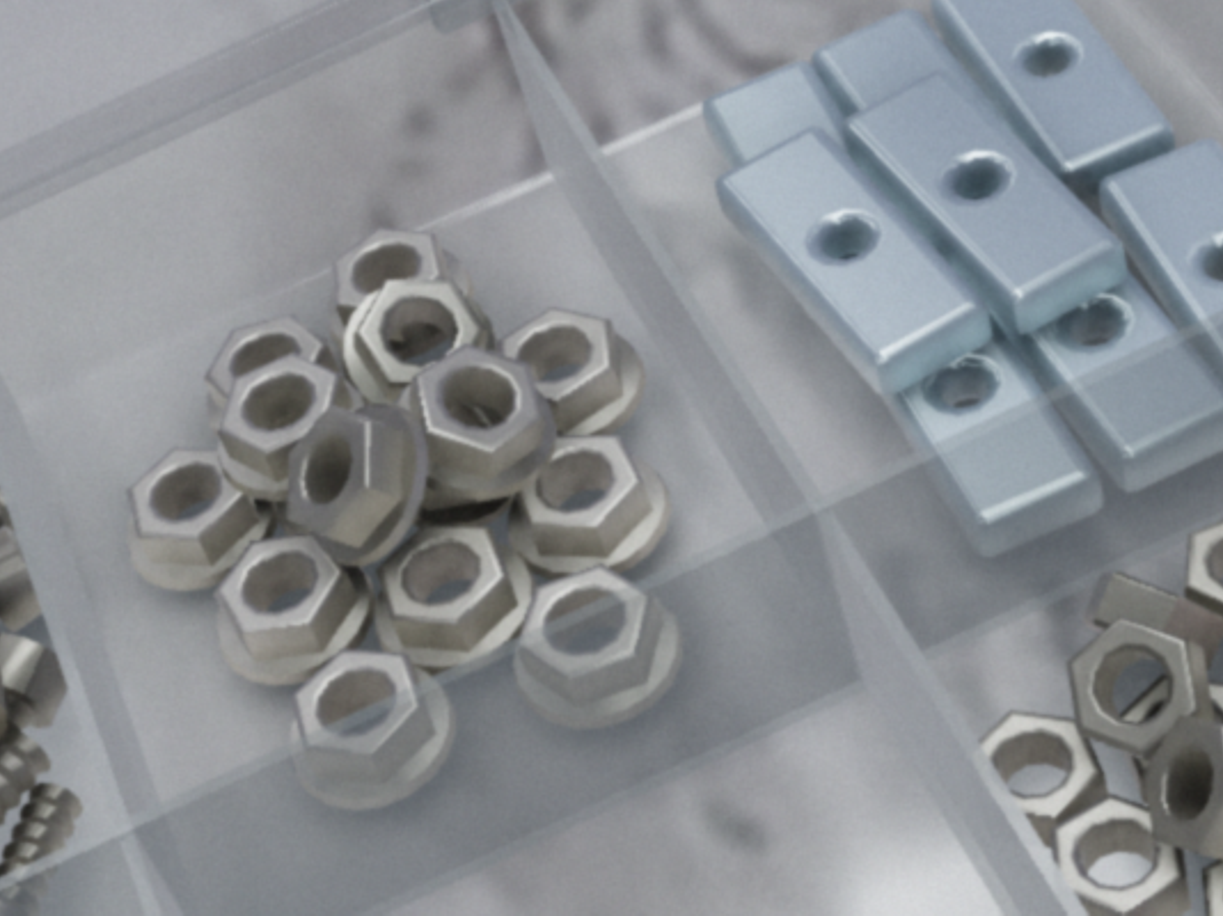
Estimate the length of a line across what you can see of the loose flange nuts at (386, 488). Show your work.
Physical size ~ 3.7 cm
Opposite edges: (220, 606), (613, 328)
Apparent size = sqrt((613 - 220)**2 + (606 - 328)**2) = 481 px
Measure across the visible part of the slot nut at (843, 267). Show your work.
Physical size ~ 1.0 cm
Opposite edges: (800, 304), (904, 215)
Apparent size = sqrt((904 - 800)**2 + (304 - 215)**2) = 137 px
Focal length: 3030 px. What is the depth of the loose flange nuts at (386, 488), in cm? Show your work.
Distance = focal length * physical size / apparent size = 3030 * 3.7 / 481 = 23.3 cm
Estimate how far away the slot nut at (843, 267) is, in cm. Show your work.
Distance = focal length * physical size / apparent size = 3030 * 1.0 / 137 = 22.1 cm
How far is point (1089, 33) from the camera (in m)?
0.24
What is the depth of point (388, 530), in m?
0.22
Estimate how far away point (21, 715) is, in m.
0.22
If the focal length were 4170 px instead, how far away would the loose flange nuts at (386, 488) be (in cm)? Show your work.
Distance = focal length * physical size / apparent size = 4170 * 3.7 / 481 = 32.1 cm
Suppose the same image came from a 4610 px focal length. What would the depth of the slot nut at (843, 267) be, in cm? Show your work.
Distance = focal length * physical size / apparent size = 4610 * 1.0 / 137 = 33.6 cm
